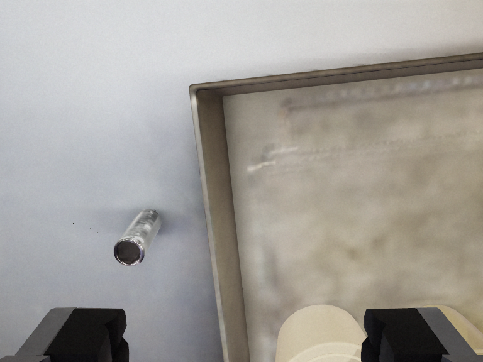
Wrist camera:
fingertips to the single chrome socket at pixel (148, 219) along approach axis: 6 inches
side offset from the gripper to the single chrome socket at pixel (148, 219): left by 2 inches
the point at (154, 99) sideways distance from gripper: left by 2 inches
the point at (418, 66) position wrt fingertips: right by 3 inches / up by 2 inches / forward by 5 inches
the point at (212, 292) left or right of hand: left
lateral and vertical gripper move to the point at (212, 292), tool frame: left by 1 inch / down by 4 inches
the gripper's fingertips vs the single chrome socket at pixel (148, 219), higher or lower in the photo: lower
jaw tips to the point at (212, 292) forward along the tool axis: 7 inches
